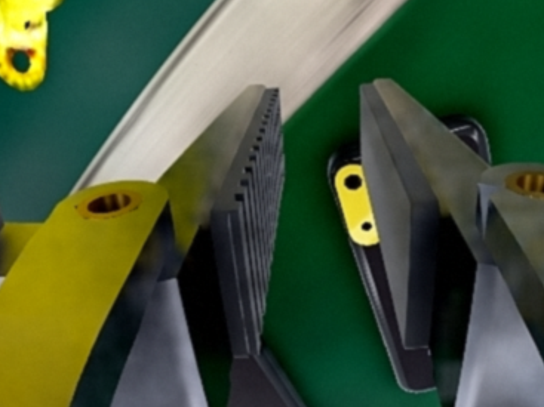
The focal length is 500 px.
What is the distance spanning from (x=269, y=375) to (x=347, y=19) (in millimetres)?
134

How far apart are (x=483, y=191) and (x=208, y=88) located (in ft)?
0.351

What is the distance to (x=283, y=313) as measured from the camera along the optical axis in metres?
0.180

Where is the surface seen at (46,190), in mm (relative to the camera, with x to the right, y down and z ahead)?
(-78, -3, 160)

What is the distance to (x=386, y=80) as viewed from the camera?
0.335 ft

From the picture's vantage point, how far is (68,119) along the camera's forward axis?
0.477ft

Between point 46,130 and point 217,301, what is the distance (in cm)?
12.1

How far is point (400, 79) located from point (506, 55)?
3.1cm

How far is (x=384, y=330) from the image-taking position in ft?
0.555

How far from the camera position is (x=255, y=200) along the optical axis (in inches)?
2.54

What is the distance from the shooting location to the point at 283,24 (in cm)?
12.3

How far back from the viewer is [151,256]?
36mm

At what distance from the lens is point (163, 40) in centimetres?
13.0

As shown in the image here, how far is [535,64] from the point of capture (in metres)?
0.123

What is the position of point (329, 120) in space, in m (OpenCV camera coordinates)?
(0.016, -0.024, 0.139)

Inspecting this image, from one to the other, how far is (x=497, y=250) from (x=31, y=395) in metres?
0.032

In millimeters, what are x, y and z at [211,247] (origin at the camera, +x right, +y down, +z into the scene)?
(-6, 5, 51)
